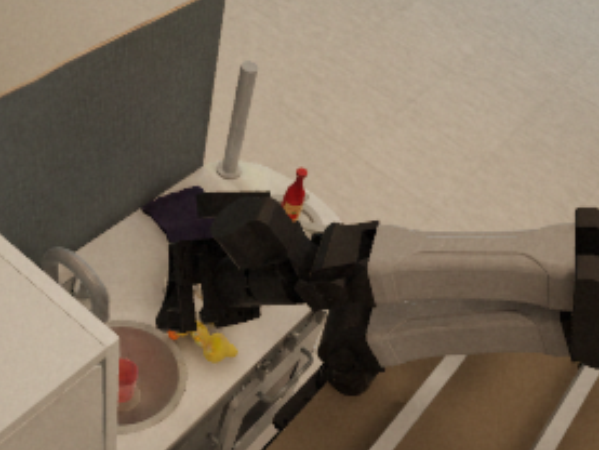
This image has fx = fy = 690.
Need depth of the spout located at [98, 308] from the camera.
approximately 770 millimeters
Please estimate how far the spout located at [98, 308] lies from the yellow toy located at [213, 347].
approximately 169 millimeters
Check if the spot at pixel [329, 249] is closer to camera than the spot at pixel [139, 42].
yes
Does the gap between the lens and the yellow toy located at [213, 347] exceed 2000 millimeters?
no
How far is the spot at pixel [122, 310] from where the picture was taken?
approximately 918 millimeters
